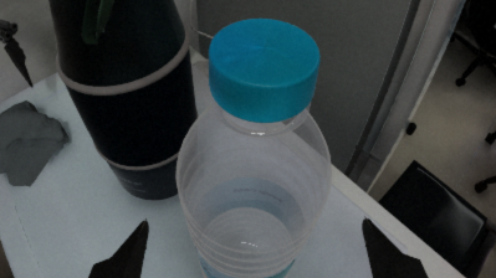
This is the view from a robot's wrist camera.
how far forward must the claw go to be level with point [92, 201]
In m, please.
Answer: About 0.120 m, forward only.
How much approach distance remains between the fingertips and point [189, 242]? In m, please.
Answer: Something like 0.088 m.
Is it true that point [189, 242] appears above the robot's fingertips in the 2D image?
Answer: No.
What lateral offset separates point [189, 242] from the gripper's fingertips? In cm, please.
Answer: Something like 5.1 cm to the left.
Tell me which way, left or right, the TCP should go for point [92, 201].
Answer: My answer: left.
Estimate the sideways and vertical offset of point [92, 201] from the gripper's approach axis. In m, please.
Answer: Move 0.150 m to the left and 0.108 m down.
